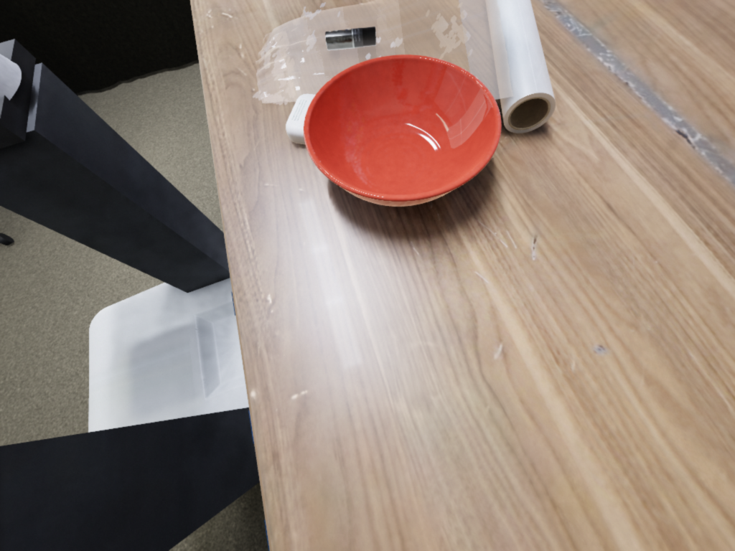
Find the distance between the cling film roll @ <527, 103> and the camera. 29.7 centimeters.
The red dish @ <380, 108> or the small black cylinder @ <369, 38>: which one is nearer the camera? The red dish.
Could you figure out which of pixel <269, 422> and pixel <611, 151> is farther away? Pixel <611, 151>.
What's the depth to pixel <310, 490>? 19.4 centimeters.
How far is pixel <109, 432> from where the picture was taken? 30.5 centimeters.
What's the distance from my viewpoint to pixel <464, 234>? 25.7 centimeters.
Guess how far pixel <165, 150> is from the lens. 150.2 centimeters.
Find the distance between pixel <657, 317> and the camera. 22.0 centimeters.
